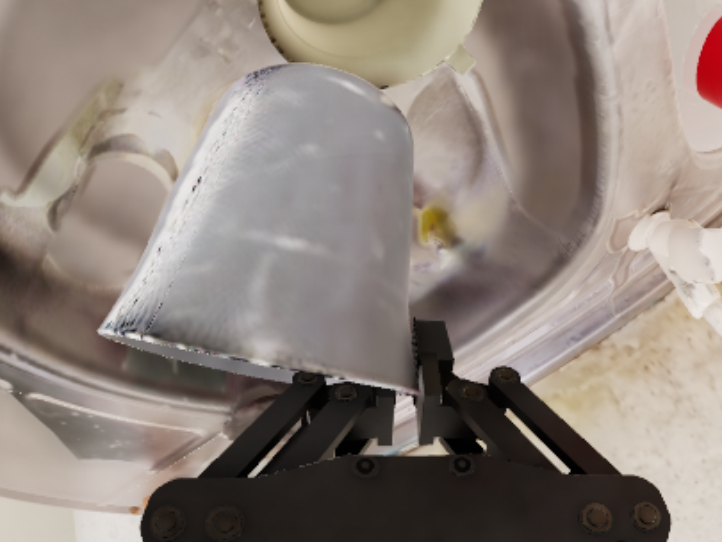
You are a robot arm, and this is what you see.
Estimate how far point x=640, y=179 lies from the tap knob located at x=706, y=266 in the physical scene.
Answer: ~7.3 cm
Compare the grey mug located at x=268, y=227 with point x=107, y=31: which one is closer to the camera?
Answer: The grey mug located at x=268, y=227
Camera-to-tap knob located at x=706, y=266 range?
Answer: ~17.2 cm
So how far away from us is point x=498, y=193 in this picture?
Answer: ~32.7 cm
